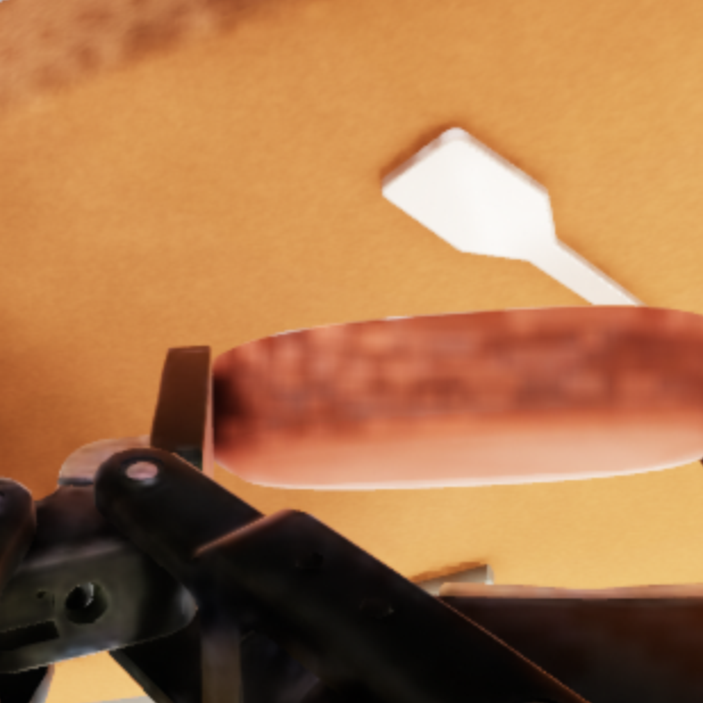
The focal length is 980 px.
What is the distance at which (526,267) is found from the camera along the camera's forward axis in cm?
24.3

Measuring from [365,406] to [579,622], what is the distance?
0.06m

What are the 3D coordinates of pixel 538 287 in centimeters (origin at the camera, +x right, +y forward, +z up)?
(4.5, 25.0, 1.5)

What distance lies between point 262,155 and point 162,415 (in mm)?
87

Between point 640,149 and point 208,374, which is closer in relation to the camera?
point 208,374

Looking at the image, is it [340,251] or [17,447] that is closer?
[340,251]

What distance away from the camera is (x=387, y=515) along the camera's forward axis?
1.158 feet

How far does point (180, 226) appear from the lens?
0.22m

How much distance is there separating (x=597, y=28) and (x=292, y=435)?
97 millimetres

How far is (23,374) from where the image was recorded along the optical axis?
26.3 centimetres

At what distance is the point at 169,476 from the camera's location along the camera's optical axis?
11.3 cm

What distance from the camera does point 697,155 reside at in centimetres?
21.7

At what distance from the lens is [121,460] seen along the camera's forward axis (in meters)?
0.12

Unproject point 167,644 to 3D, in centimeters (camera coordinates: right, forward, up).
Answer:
(-2.3, 12.0, -3.7)

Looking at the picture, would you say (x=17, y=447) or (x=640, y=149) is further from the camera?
(x=17, y=447)

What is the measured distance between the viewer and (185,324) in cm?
25.0
